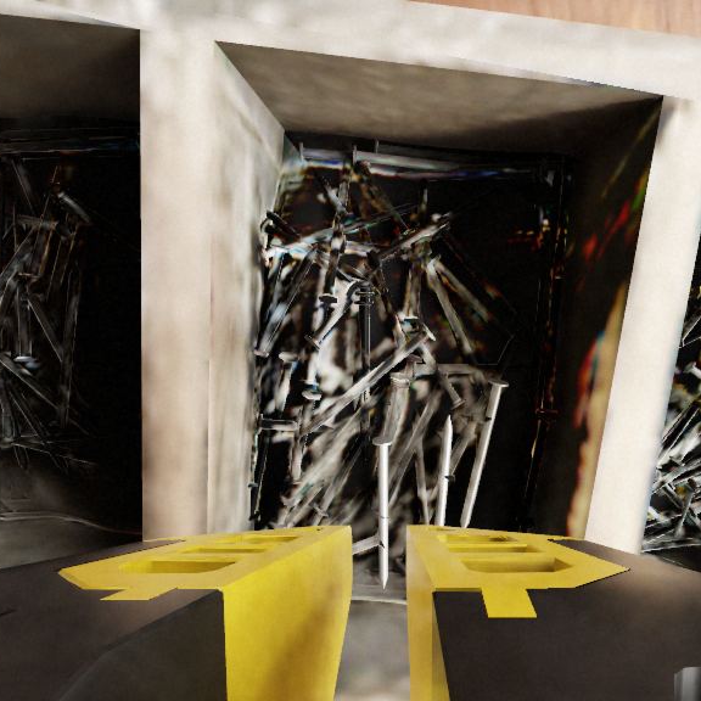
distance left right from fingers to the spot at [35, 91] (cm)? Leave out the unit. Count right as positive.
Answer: -8.7
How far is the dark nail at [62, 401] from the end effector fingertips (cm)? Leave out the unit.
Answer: 10.5
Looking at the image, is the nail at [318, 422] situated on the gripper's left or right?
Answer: left
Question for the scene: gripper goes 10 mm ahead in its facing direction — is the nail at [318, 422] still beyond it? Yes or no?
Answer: yes
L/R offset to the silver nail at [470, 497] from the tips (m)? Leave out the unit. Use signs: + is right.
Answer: +0.022
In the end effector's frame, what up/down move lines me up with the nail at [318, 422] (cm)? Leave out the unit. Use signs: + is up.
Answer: +2.3
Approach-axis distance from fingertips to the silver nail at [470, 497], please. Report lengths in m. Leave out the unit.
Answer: 0.023
